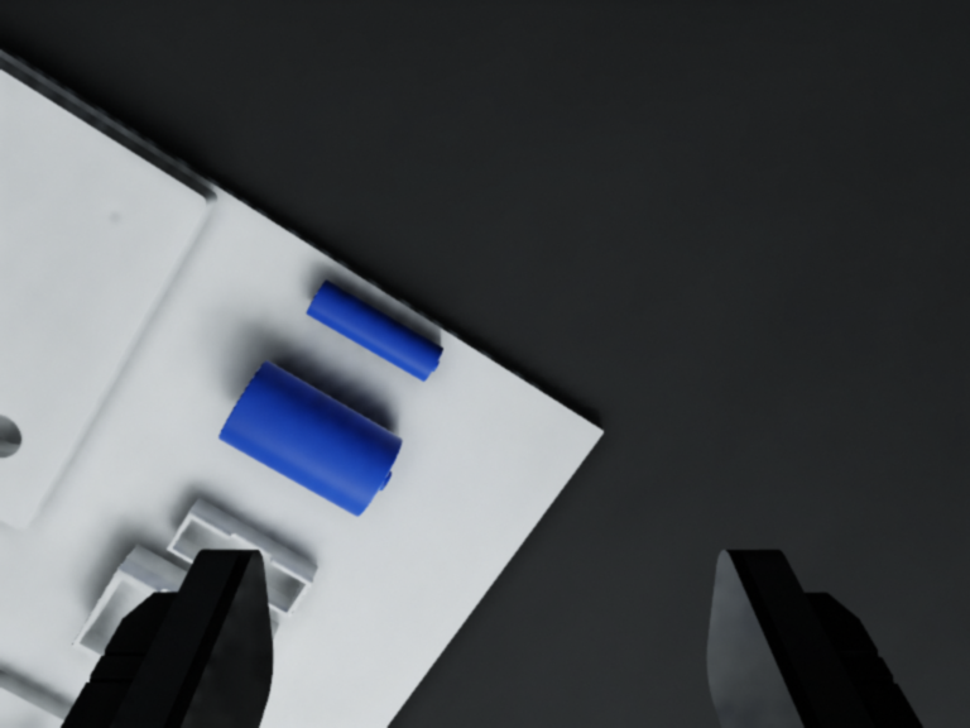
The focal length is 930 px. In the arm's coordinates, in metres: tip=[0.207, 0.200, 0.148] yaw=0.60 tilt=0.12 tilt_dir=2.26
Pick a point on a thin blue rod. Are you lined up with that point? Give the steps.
Thin blue rod: pixel (409, 349)
Where the gripper would land: (493, 269)
Offset right in the image ≈ -0.030 m
Offset up in the image ≈ -0.024 m
Image right, in the arm's axes = (cos(yaw), sin(yaw)) = (cos(0.60), sin(0.60)) = (0.825, 0.565)
Image up, in the arm's axes = (-sin(yaw), cos(yaw)) = (-0.565, 0.825)
Move = offset right * image right + offset up * image up = -0.030 * (0.825, 0.565) + (-0.024) * (-0.565, 0.825) = (-0.011, -0.037) m
Goal = tip + move = (0.207, 0.200) + (-0.011, -0.037) = (0.196, 0.163) m
Length of the move = sqrt((-0.011)^2 + (-0.037)^2) = 0.039 m
Lined up (within 0.02 m)? 0.039 >= 0.02, so no
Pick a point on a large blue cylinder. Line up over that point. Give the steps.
Large blue cylinder: pixel (349, 468)
Where the gripper would land: (493, 269)
Offset right in the image ≈ -0.050 m
Offset up in the image ≈ -0.063 m
Image right, in the arm's axes = (cos(yaw), sin(yaw)) = (cos(0.60), sin(0.60)) = (0.825, 0.565)
Image up, in the arm's axes = (-sin(yaw), cos(yaw)) = (-0.565, 0.825)
Move = offset right * image right + offset up * image up = -0.050 * (0.825, 0.565) + (-0.063) * (-0.565, 0.825) = (-0.006, -0.080) m
Goal = tip + move = (0.207, 0.200) + (-0.006, -0.080) = (0.201, 0.120) m
Length of the move = sqrt((-0.006)^2 + (-0.080)^2) = 0.080 m
Lined up already (within 0.02 m)? 0.080 >= 0.02, so no
